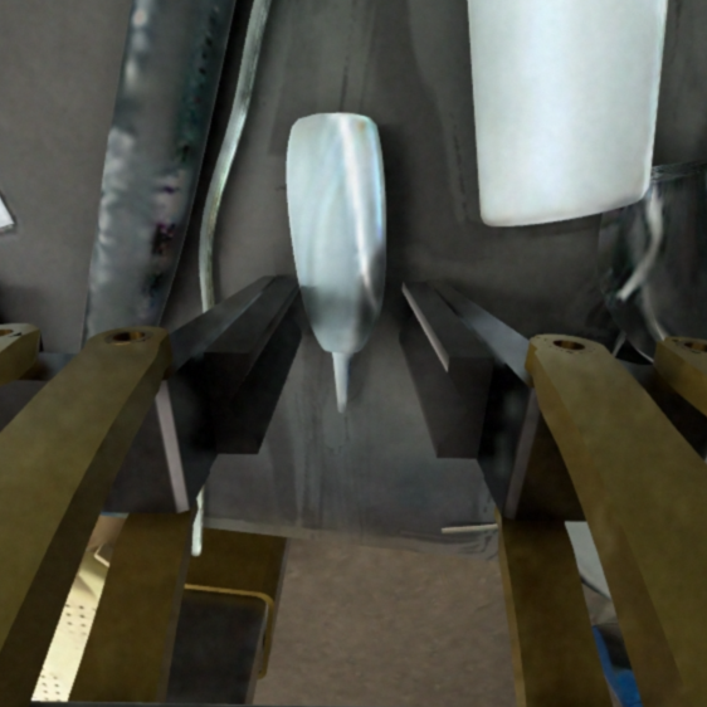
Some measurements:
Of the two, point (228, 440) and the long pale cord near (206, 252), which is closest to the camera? point (228, 440)
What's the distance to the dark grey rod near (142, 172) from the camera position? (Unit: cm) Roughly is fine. ~10 centimeters
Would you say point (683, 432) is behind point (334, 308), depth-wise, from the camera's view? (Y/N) N
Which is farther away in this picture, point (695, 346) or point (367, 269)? point (367, 269)
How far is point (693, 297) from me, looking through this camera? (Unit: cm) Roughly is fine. ~10 centimeters
